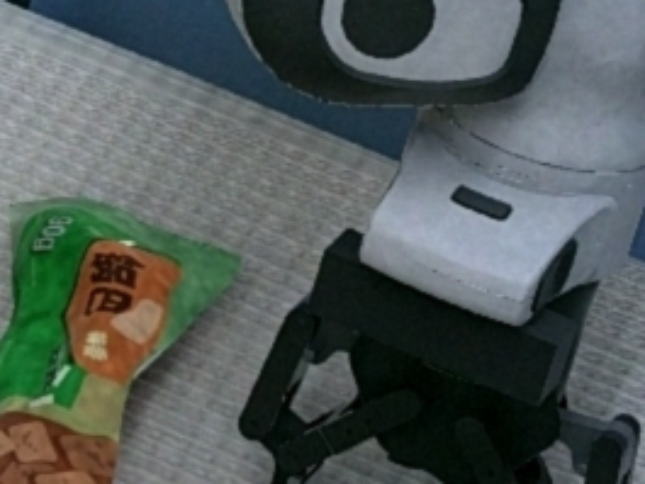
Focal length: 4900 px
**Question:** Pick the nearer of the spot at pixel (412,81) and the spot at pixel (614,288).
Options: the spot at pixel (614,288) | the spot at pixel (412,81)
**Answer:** the spot at pixel (412,81)

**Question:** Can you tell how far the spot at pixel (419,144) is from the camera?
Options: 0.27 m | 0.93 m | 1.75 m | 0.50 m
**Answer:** 1.75 m

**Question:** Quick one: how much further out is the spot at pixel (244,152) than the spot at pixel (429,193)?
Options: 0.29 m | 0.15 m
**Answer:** 0.29 m

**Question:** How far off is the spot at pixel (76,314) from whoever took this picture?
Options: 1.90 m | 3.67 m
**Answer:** 1.90 m

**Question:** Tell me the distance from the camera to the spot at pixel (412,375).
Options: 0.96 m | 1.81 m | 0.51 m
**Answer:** 1.81 m

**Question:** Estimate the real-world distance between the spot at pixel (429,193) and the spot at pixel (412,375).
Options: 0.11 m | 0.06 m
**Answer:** 0.11 m

